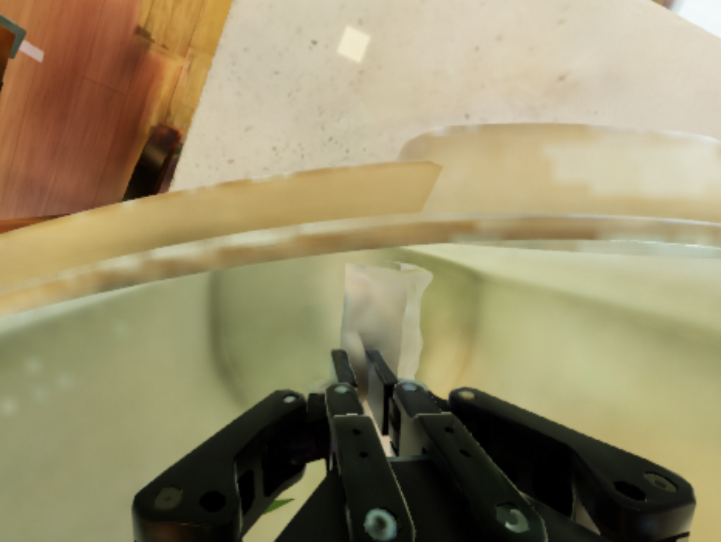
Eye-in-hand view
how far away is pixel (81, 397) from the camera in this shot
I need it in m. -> It's about 0.115 meters away.
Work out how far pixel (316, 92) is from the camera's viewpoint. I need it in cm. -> I'd say 22.4 centimeters.
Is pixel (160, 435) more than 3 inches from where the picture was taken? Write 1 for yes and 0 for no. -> 1
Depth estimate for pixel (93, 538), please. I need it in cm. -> The depth is 11.2 centimeters.
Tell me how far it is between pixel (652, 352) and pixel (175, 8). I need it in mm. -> Straight line: 1318 millimeters.
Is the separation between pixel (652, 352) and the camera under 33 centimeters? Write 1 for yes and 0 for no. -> 1
